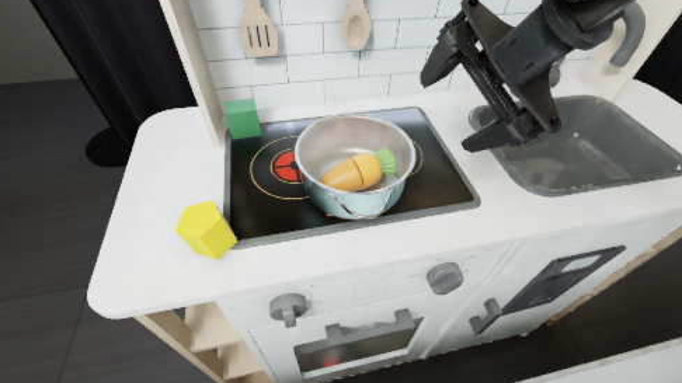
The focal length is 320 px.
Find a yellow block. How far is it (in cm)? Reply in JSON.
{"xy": [211, 232], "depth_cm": 27.5}
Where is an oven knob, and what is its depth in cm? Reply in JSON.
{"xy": [452, 279], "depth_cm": 35.5}
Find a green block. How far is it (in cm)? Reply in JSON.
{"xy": [249, 124], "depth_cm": 39.9}
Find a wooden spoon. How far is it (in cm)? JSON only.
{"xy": [354, 31], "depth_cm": 39.0}
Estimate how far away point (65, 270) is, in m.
0.883
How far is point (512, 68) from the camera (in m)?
0.190
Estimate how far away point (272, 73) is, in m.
0.425
